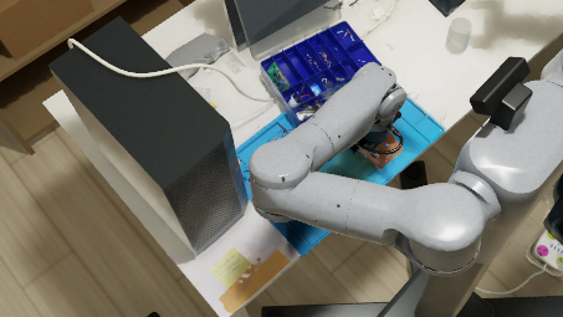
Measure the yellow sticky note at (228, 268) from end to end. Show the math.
Actual span ≈ 7.4 cm
Edge pixels: (218, 279), (242, 255)
Span in the image = √((242 - 218)² + (279 - 255)²) = 34 px
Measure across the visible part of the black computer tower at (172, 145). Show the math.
Actual span ≈ 46.2 cm
Edge pixels: (91, 56), (239, 219)
Span in the image = √((239 - 91)² + (219 - 56)²) = 220 px
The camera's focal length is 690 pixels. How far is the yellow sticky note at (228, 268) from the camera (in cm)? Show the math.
Depth = focal length × actual span / span in the image = 690 × 7.4 / 34 = 150.2 cm
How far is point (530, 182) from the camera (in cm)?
104.6
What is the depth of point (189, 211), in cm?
131.9
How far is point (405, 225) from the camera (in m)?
1.03
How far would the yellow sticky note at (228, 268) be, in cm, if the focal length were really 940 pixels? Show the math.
Depth = focal length × actual span / span in the image = 940 × 7.4 / 34 = 204.6 cm
